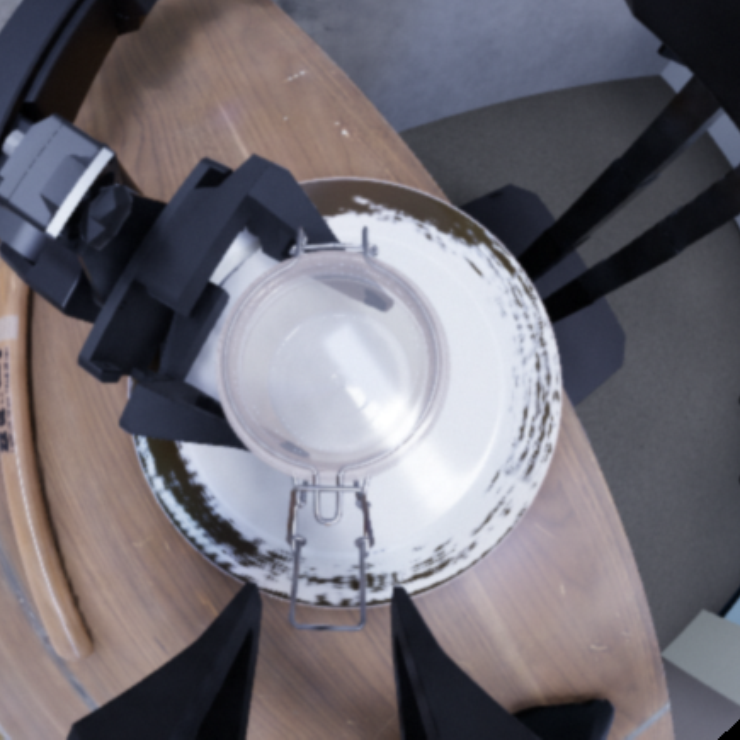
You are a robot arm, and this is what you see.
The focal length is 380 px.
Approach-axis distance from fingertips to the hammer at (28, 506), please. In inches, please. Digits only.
2.6
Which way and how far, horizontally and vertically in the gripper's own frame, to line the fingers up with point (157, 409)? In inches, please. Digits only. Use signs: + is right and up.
-2.5, 1.9
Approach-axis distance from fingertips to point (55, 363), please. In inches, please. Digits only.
5.4
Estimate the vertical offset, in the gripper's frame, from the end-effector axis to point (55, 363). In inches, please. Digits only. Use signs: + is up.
0.9
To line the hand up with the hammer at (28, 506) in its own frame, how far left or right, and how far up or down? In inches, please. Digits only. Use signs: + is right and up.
-8.6, -2.3
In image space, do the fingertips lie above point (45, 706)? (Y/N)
Y.
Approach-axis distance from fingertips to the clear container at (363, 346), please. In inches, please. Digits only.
1.4
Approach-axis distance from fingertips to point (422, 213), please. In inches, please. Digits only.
6.7
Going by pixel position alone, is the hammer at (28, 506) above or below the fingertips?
Above.
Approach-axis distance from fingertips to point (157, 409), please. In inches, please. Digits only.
1.5
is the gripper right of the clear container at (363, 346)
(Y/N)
N.
